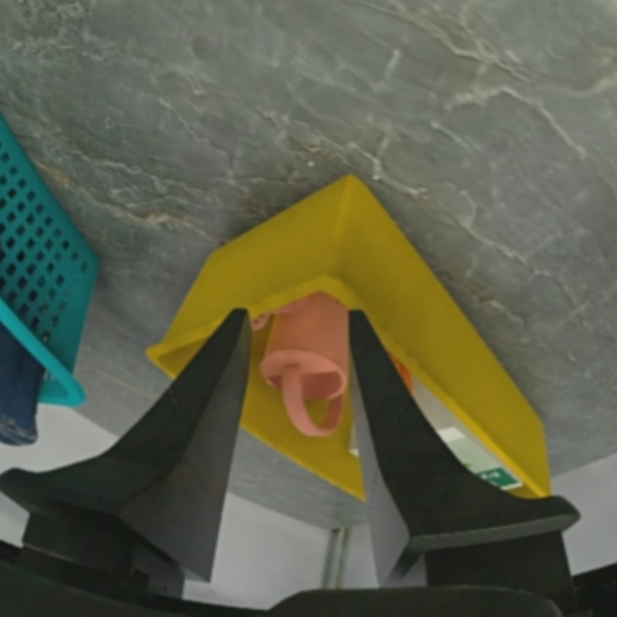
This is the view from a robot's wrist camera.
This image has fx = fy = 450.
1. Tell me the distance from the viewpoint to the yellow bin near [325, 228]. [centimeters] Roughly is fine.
Approximately 19 centimeters.
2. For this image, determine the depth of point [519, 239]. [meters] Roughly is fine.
0.23 meters, roughly.
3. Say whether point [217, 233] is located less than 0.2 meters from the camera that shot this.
No
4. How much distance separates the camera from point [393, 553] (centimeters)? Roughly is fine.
Point [393, 553] sits about 7 centimeters away.
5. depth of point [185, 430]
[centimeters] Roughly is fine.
9 centimeters from the camera.
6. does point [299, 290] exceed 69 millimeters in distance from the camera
Yes
